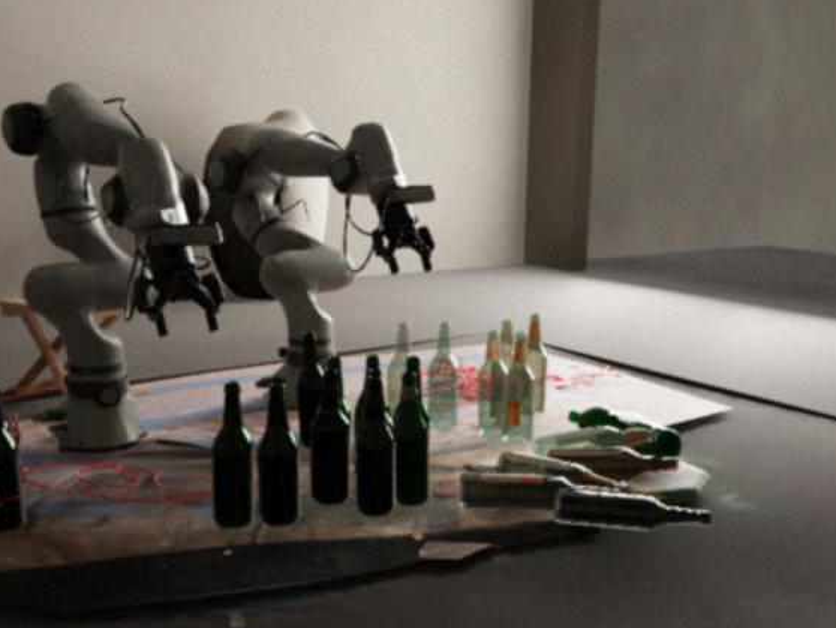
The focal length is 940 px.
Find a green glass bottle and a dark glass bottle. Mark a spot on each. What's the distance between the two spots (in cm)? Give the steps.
Green glass bottle: pixel (232, 438), depth ≈ 163.0 cm
Dark glass bottle: pixel (609, 511), depth ≈ 169.5 cm
Gap in the image plane ≈ 66.9 cm
Depth gap = 169.5 − 163.0 = 6.5 cm
Total distance = √(gap in the image plane² + depth gap²) = √(66.9² + 6.5²) = 67.2 cm
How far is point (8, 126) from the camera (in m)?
1.865
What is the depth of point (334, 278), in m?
2.326
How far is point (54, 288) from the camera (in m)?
1.891
